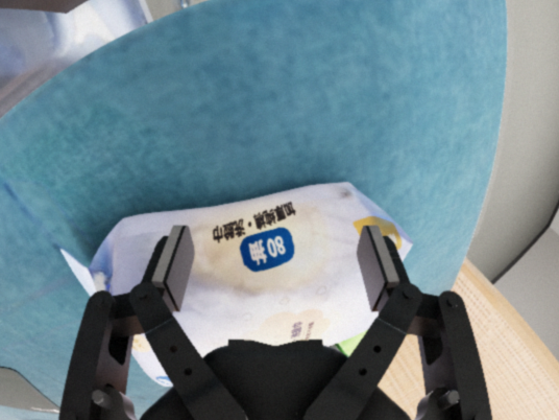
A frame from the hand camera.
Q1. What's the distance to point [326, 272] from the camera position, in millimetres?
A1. Roughly 160 mm.

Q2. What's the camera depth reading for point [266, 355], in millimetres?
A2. Roughly 80 mm.

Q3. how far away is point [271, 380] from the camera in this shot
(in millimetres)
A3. Roughly 73 mm.

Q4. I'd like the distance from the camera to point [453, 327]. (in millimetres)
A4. Roughly 82 mm.

